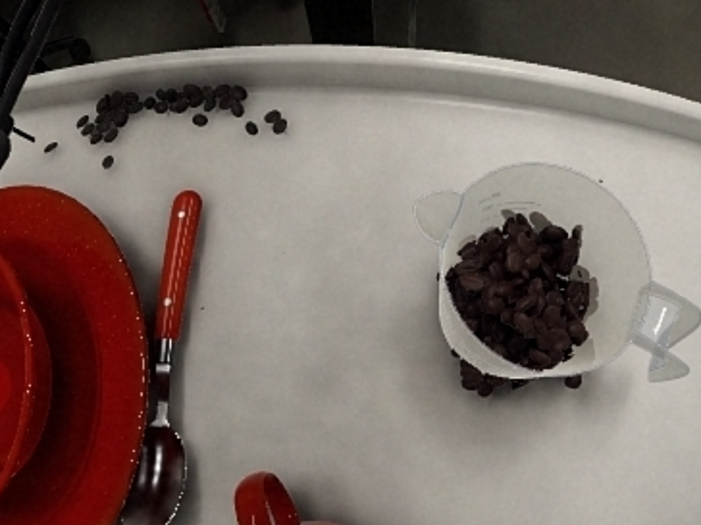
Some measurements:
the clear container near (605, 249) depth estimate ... 20.3 centimeters
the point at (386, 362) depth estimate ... 25.2 centimeters
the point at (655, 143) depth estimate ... 28.3 centimeters
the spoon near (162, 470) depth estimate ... 24.1 centimeters
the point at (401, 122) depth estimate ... 29.7 centimeters
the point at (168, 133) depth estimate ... 31.0 centimeters
